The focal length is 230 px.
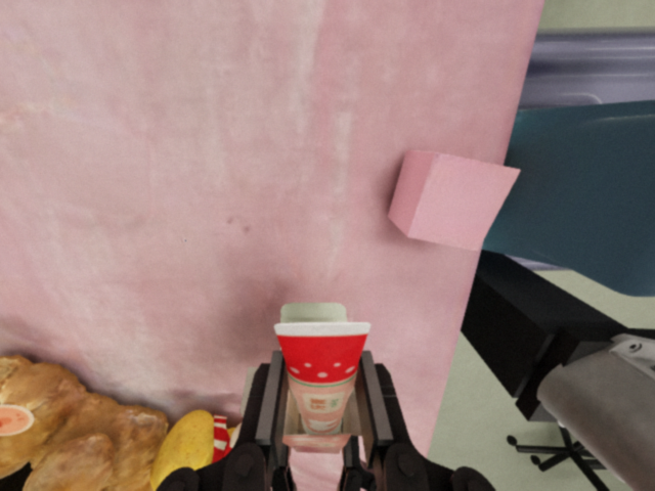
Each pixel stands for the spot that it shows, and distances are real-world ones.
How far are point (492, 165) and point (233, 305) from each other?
31.3 cm

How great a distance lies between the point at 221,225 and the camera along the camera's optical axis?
0.26 metres

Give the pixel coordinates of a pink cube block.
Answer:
(426, 185)

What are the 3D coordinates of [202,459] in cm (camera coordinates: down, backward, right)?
(29.9, -31.7, -17.8)

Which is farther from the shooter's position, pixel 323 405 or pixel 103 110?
pixel 103 110

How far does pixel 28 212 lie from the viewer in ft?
0.79

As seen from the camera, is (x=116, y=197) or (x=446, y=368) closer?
(x=116, y=197)

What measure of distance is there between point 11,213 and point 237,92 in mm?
290

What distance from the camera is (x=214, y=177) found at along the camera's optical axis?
0.24 m

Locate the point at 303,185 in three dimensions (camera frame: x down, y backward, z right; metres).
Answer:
(-0.063, -0.249, -0.028)

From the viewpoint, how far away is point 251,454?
2.87 inches

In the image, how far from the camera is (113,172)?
231 mm

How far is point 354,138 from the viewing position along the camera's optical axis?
0.768ft

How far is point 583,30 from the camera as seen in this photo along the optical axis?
509 mm

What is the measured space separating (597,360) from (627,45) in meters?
0.63

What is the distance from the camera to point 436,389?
391 mm

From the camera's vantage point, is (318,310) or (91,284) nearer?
(318,310)

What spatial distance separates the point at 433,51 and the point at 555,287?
50.6 centimetres
